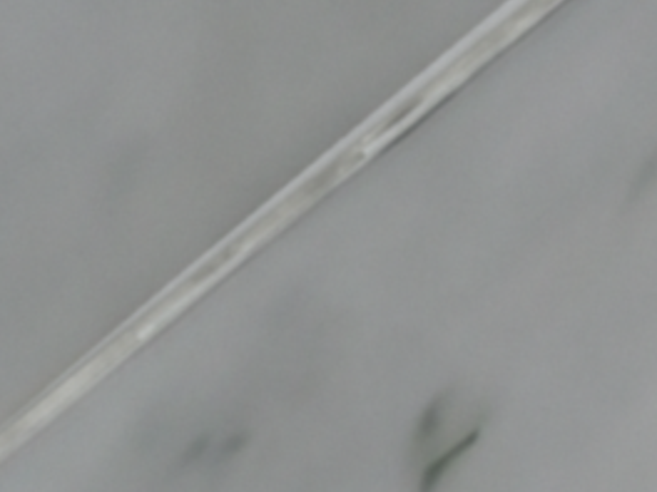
The depth of the spot at pixel (352, 123) is 546mm.
The depth of the spot at pixel (546, 334) is 606mm.
The depth of the spot at pixel (449, 388) is 592mm.
The depth of the spot at pixel (46, 264) is 507mm.
The depth of the spot at pixel (406, 421) is 587mm.
